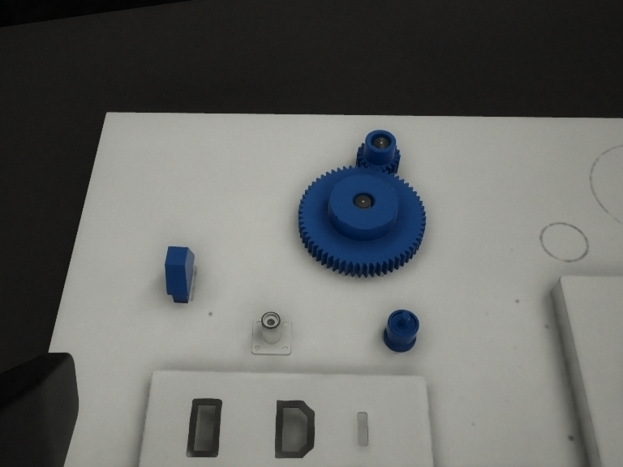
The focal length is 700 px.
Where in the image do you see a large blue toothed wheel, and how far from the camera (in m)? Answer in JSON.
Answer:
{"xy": [337, 221], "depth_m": 0.331}

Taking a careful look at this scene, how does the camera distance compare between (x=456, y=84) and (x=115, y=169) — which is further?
(x=456, y=84)

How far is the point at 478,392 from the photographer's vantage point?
0.997 ft

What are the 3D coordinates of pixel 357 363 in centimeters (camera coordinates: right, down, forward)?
(2.0, 5.8, 31.0)

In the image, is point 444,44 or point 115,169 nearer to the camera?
point 115,169

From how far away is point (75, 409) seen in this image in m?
0.106

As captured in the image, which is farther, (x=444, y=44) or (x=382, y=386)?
(x=444, y=44)

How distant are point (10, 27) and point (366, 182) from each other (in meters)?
0.271

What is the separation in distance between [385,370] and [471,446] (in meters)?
0.047

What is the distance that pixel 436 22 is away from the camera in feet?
1.496

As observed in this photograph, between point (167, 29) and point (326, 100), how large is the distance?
0.121 metres

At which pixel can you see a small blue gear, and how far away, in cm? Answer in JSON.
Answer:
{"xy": [370, 155], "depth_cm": 35.8}

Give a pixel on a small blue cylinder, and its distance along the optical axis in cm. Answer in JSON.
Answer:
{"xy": [397, 339], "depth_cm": 30.4}

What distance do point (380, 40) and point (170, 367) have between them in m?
0.253

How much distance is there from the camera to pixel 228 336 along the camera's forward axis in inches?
12.47

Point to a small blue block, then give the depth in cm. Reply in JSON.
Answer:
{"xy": [184, 273], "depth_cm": 30.9}

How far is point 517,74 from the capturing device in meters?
0.429

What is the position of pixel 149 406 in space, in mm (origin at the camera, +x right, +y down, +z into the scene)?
(-67, 72, 288)

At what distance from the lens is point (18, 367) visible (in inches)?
3.79

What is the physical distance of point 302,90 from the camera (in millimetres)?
419

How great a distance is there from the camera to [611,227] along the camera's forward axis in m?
0.355
